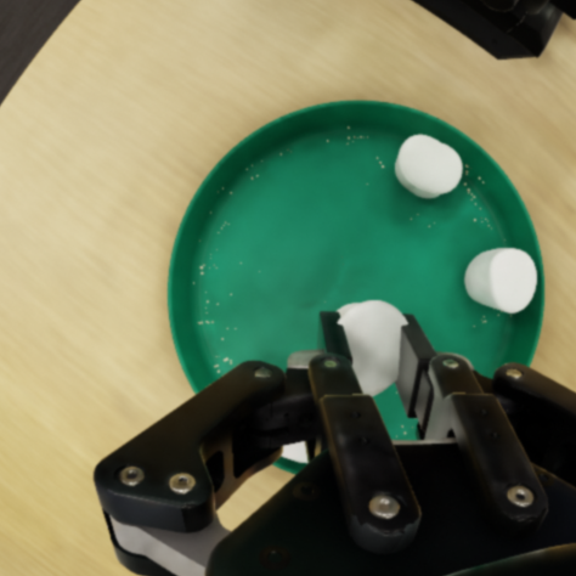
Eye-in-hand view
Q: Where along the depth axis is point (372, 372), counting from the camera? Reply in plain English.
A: The distance from the camera to point (372, 372) is 0.157 m.
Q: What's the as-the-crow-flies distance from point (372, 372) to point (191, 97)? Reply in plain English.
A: The actual distance between point (372, 372) and point (191, 97) is close to 0.167 m.
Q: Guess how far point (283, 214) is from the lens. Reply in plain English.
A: The depth of point (283, 214) is 0.226 m.
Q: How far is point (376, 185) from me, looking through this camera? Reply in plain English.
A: Point (376, 185) is at a depth of 0.225 m.
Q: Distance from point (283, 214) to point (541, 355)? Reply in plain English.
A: The actual distance between point (541, 355) and point (283, 214) is close to 0.162 m.
